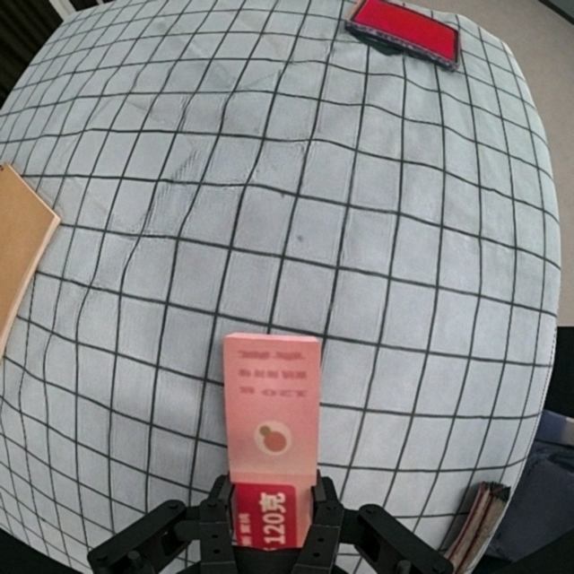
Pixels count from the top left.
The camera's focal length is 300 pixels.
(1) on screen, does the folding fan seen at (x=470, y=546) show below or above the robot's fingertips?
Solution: below
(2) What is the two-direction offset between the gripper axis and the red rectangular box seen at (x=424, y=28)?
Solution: 160 mm to the right; 410 mm up
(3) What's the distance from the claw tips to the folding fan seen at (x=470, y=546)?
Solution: 199 mm
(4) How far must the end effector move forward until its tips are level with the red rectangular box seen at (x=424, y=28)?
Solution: 32 mm
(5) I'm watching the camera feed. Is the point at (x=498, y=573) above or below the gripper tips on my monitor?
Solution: below
